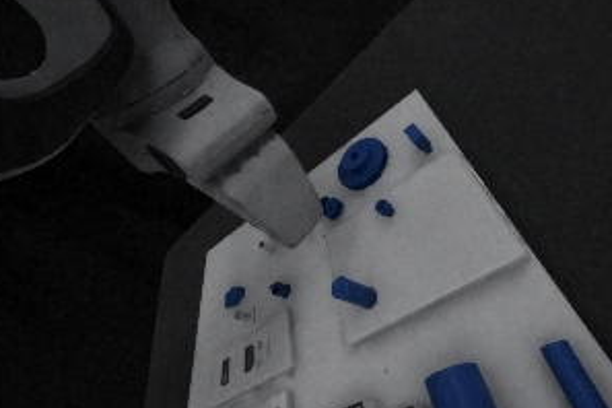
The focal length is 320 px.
What's the grasp width for the blue round gear? Round it.
6 cm
distance camera the thin blue rod at pixel <588, 394>
Round it.
15 cm
How much distance separates the camera from the large blue cylinder at pixel <454, 406>? Round it.
17 cm
